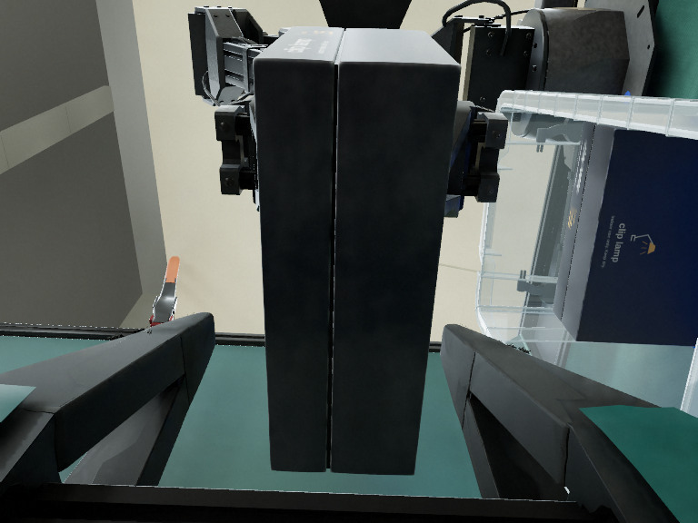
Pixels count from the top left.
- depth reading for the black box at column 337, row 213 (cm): 15.8
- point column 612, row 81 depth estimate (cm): 51.2
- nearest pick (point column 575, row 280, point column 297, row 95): point column 297, row 95
